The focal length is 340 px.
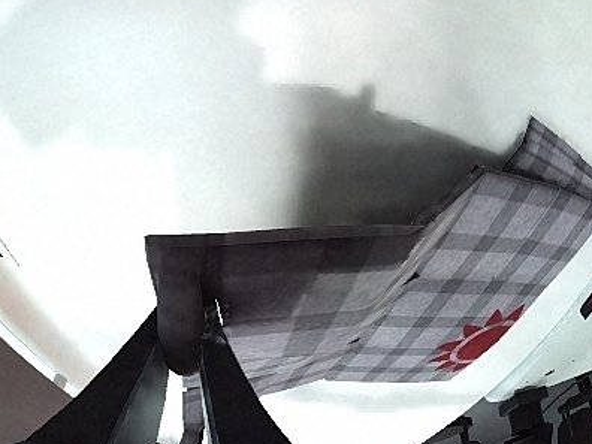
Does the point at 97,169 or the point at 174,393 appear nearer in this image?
the point at 97,169

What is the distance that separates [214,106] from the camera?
14.3 cm

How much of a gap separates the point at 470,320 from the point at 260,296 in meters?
0.21

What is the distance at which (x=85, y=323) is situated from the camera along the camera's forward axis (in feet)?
0.94

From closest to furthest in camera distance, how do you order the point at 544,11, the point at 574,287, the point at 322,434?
the point at 544,11 < the point at 574,287 < the point at 322,434

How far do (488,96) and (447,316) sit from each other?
158 mm

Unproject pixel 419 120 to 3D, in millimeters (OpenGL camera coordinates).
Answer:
(60, 46, -149)

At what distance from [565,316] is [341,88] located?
38.3 cm

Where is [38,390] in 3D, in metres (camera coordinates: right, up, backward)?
(-0.375, -0.273, -0.360)

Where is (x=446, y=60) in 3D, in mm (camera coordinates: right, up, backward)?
(70, 69, -129)

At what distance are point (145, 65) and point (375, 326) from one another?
0.713ft

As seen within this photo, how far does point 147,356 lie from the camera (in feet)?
0.24

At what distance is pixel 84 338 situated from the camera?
310 millimetres

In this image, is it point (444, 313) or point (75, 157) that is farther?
point (444, 313)

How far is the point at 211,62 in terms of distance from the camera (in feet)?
0.42

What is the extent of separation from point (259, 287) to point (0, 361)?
0.46 m

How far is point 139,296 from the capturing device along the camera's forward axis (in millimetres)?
244

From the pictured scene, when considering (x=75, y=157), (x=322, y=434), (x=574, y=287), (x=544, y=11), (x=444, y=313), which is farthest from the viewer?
(x=322, y=434)

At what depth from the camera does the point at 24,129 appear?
14.2cm

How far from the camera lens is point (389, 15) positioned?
0.12 meters

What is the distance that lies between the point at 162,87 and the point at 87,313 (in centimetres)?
24.5

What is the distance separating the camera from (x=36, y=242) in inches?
8.10

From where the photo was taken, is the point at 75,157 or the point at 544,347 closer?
the point at 75,157
